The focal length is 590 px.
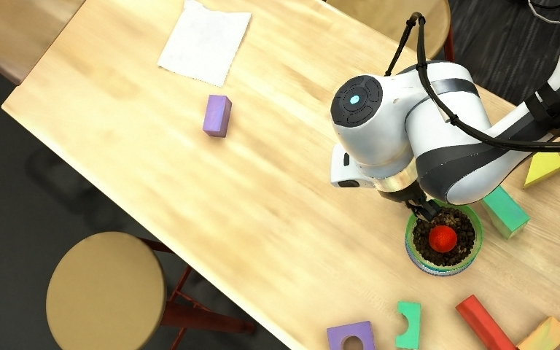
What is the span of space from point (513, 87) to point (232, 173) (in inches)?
52.70

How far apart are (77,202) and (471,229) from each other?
1.844 metres

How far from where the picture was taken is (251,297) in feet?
3.604

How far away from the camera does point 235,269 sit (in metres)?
1.121

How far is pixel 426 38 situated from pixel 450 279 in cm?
71.0

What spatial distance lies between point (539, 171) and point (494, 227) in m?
0.122

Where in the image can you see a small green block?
(413,343)

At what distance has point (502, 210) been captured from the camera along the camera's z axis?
96.0 centimetres

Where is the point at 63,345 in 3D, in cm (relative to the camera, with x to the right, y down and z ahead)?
(-55.3, 43.6, 150.7)

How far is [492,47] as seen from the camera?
215.8 cm

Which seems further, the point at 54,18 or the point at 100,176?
the point at 54,18

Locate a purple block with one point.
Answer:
(337,342)

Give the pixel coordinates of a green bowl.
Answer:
(473, 221)

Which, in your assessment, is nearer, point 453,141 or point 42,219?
point 453,141

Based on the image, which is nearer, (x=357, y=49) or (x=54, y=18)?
(x=357, y=49)

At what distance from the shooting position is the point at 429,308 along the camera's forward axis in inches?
40.04

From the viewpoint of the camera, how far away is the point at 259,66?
123.1 centimetres

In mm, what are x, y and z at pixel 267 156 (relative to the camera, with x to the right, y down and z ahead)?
(-24, -37, 1169)

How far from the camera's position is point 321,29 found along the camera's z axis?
1219 millimetres

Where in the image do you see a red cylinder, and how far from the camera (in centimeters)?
[496, 337], 94.3 centimeters

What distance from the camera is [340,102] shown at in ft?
2.326
